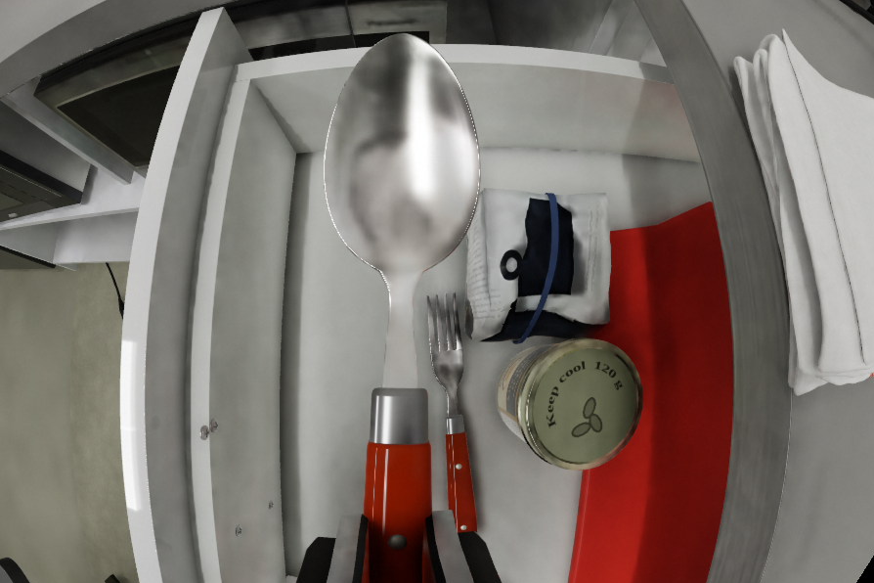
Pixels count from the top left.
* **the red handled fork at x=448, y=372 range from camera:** 273 mm.
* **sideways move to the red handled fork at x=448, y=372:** 40 mm to the right.
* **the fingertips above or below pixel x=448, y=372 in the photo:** Below.
